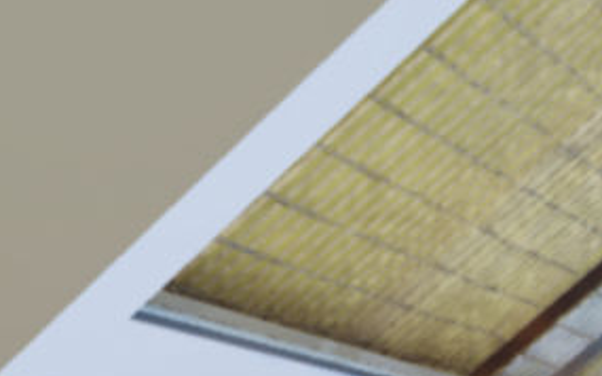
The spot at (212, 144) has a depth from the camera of 30.5 in.
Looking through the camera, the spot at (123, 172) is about 29.7 in away.
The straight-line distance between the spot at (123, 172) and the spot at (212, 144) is 2.0 in.
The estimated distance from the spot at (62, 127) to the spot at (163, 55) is 2.3 in.
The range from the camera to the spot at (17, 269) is 30.3 in.
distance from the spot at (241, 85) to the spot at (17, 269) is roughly 5.9 in
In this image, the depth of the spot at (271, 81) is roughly 30.0 in.
